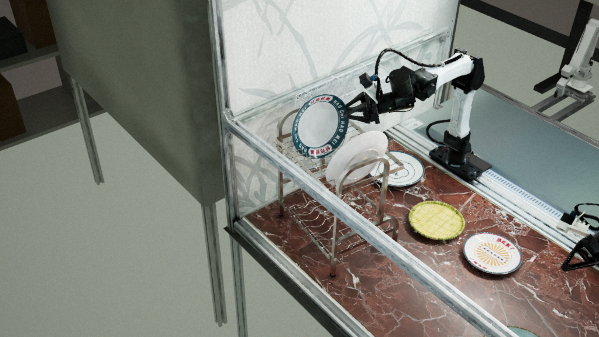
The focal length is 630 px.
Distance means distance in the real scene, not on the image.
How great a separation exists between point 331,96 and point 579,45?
122.6 centimetres

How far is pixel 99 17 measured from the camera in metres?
2.318

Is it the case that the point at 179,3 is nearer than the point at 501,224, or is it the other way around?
the point at 179,3

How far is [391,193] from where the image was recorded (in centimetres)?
219.1

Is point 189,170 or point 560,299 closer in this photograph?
point 560,299

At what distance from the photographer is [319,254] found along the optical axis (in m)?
1.959

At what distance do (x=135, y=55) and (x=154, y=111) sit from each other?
20.6 cm

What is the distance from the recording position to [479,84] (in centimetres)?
203.4

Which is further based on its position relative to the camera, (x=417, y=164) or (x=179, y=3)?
(x=417, y=164)

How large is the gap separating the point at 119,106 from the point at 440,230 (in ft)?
4.448

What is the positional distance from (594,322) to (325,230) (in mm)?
822

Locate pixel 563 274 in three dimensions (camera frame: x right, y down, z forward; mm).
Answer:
(797, 319, 1904)

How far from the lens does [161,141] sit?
2.315m

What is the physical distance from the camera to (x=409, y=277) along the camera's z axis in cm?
189.0

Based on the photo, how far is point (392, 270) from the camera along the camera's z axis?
1.912 metres

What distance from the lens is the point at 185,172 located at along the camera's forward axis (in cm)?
224.0

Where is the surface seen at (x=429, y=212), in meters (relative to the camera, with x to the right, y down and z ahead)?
(0.434, 0.145, 2.104)
